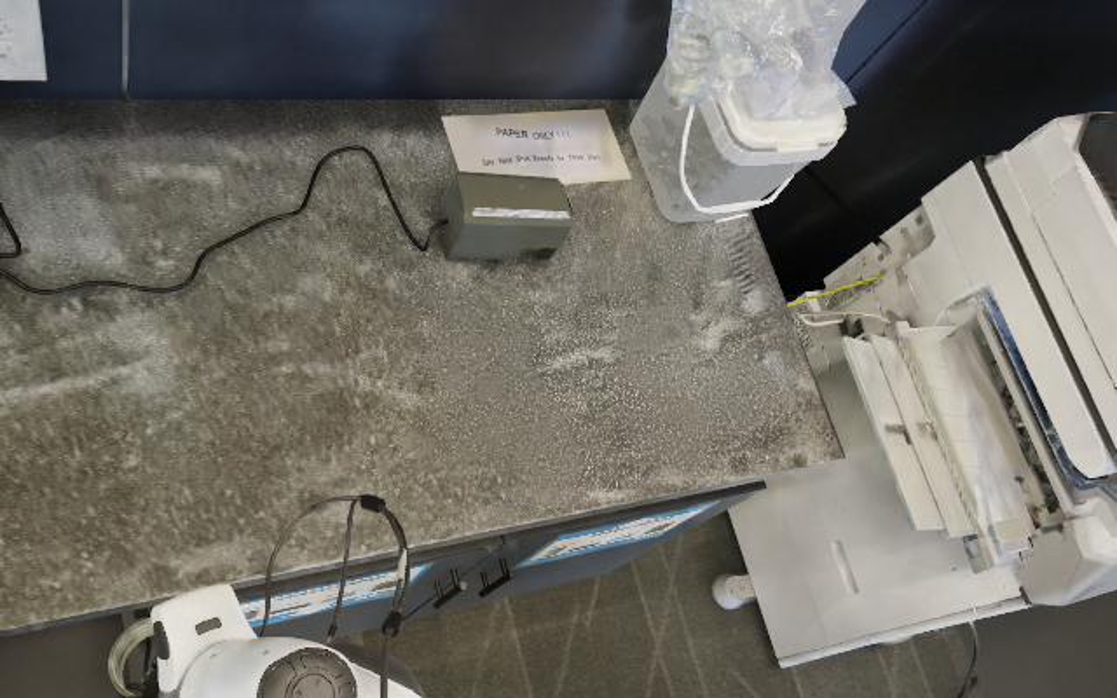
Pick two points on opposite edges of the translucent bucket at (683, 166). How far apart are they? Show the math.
Physical size ≈ 24.8 cm
Edge pixels: (632, 122), (780, 193)
Size in pixels = √((780 - 632)² + (193 - 122)²) = 164 px
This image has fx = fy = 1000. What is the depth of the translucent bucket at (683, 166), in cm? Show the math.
Distance from the camera = focal length × physical size / size in pixels = 1000 × 24.8 / 164 = 151.2 cm
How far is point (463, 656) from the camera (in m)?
1.997
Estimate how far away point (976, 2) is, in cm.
159.9
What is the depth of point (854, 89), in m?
1.756
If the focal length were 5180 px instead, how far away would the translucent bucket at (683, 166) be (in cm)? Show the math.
Distance from the camera = focal length × physical size / size in pixels = 5180 × 24.8 / 164 = 783.3 cm
